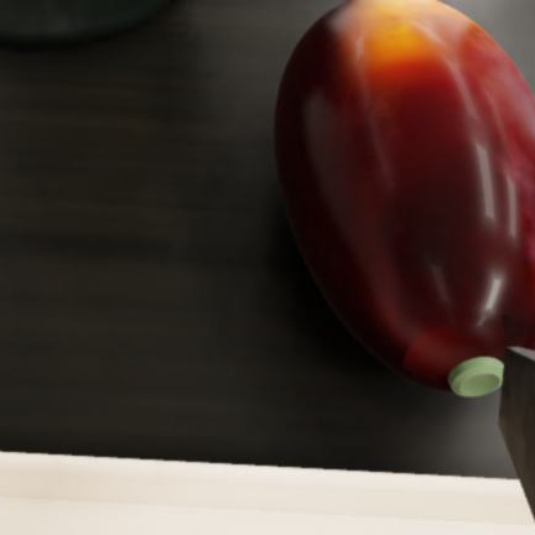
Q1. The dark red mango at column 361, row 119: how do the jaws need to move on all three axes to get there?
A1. right 4.1 centimetres; up 2.4 centimetres; forward 10.0 centimetres

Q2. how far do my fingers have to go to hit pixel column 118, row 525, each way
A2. left 1.2 centimetres; down 5.4 centimetres; forward 6.0 centimetres

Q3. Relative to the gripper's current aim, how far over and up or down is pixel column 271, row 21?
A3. right 3.0 centimetres; up 4.7 centimetres

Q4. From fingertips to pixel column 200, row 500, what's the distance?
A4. ~7.8 centimetres

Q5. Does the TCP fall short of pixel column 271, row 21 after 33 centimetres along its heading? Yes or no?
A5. no

